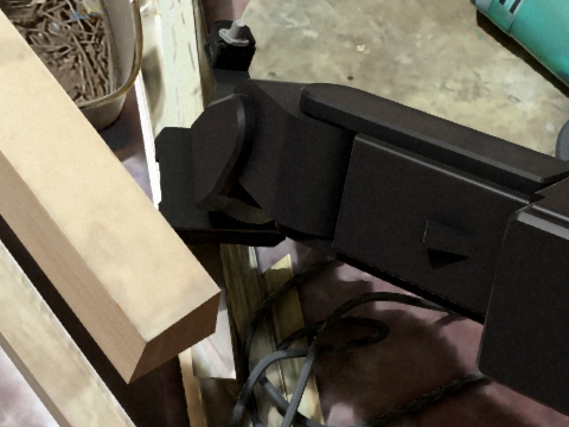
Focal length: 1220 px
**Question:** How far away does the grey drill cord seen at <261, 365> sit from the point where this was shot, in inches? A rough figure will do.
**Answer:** 33

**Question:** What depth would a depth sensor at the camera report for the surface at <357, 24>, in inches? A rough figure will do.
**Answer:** 39

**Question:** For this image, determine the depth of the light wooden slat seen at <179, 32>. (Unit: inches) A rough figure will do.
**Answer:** 35

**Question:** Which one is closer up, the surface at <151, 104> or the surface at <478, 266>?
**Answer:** surface at <478, 266>

